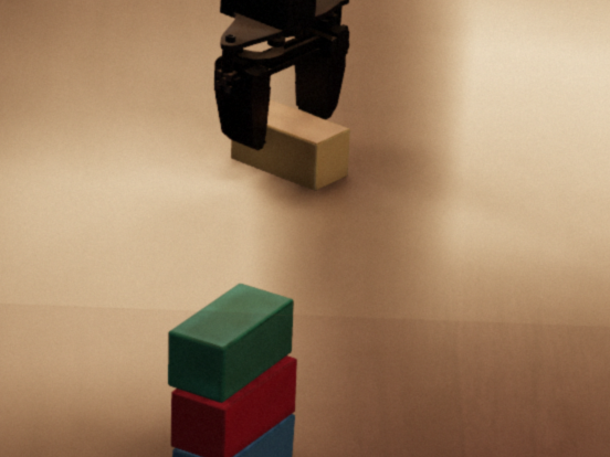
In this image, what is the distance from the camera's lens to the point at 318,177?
71.75 inches

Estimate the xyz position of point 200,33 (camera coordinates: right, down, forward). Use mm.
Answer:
(-62, -116, 2019)

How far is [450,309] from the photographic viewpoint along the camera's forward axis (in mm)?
1705

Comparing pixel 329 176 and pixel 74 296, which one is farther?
pixel 329 176

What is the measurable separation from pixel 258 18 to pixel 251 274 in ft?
0.509

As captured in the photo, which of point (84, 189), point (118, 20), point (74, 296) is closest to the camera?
point (74, 296)

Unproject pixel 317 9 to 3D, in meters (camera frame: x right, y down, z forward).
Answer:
(0.007, -0.118, 1.829)

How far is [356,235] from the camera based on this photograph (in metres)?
1.778

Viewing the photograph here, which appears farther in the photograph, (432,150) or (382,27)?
(382,27)

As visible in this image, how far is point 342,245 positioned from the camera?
69.55 inches

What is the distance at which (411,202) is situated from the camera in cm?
181.7

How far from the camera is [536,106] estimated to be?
194.0 centimetres

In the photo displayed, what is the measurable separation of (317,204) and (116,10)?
29.1 cm

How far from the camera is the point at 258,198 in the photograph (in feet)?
5.955

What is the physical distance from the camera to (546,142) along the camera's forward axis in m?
1.895

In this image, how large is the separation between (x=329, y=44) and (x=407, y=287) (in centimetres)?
17.5

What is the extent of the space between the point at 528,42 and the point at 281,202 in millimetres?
278

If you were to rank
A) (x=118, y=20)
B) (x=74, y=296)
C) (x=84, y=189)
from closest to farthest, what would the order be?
1. (x=74, y=296)
2. (x=84, y=189)
3. (x=118, y=20)

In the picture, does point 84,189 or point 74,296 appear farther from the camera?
point 84,189

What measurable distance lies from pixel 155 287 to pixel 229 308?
20.7 cm

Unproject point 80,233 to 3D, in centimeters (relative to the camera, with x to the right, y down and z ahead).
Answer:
(-11.7, 0.3, 176.7)

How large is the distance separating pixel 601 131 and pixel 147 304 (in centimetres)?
33.8

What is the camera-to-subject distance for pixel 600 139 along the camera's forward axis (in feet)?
6.239
